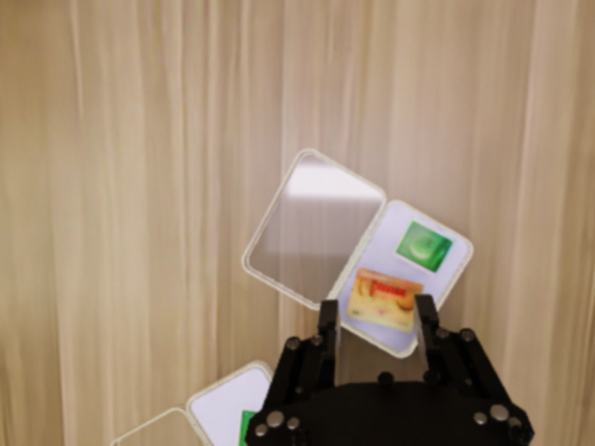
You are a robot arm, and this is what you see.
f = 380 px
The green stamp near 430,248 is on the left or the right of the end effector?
Right.

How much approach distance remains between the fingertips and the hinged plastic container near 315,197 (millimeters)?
66 mm.

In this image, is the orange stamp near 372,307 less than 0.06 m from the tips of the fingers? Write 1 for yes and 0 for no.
1

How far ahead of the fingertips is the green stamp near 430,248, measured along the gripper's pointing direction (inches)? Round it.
2 in.

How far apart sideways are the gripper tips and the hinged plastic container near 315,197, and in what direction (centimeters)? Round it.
3 cm to the left.

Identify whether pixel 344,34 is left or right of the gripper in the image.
Left.

